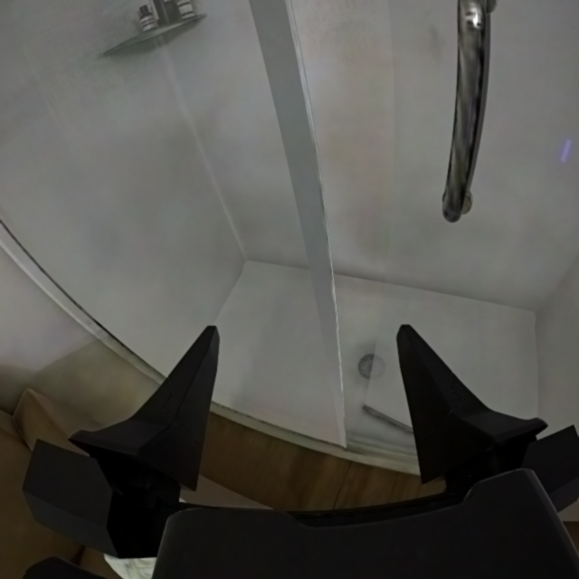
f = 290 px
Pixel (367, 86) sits 26.0in from the camera.
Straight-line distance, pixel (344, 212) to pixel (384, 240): 7.8in.
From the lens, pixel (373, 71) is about 24.2in away.
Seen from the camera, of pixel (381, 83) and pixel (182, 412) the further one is pixel (381, 83).
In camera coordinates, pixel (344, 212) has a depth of 42.3in.
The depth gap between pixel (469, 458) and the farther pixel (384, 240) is 40.8in.
